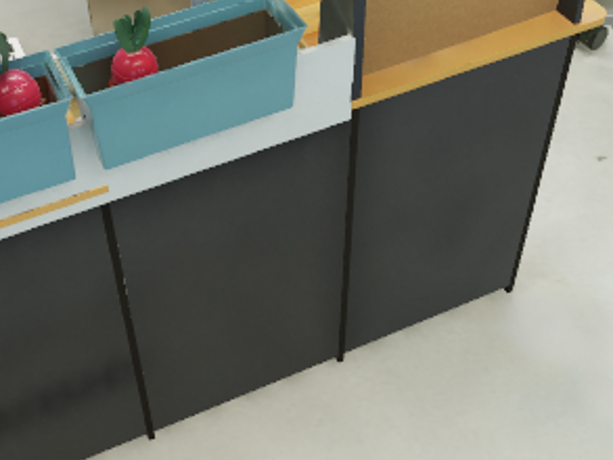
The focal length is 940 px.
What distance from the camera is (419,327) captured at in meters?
1.66

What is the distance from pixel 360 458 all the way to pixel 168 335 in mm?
375

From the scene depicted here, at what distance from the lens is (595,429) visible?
1539 millimetres

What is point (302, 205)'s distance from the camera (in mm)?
1280

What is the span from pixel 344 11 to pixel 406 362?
2.313 ft

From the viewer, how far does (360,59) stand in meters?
1.14

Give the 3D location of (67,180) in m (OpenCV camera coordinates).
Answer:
(-0.260, -0.053, 1.008)

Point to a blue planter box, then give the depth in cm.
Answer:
[233,57], 98.9 cm

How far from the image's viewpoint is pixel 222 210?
1210 millimetres

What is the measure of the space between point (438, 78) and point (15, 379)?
0.68 metres

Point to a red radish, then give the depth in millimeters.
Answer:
(13, 86), 933 millimeters

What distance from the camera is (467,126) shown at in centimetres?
133.1

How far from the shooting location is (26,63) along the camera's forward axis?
981 millimetres

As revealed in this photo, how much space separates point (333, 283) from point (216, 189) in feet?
1.09

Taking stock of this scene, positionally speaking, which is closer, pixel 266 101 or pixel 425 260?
pixel 266 101

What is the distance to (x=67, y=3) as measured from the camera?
2.31 metres

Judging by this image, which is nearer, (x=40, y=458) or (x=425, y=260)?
(x=40, y=458)

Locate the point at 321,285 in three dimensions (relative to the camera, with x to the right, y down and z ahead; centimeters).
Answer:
(2.0, 8.2, 142.9)
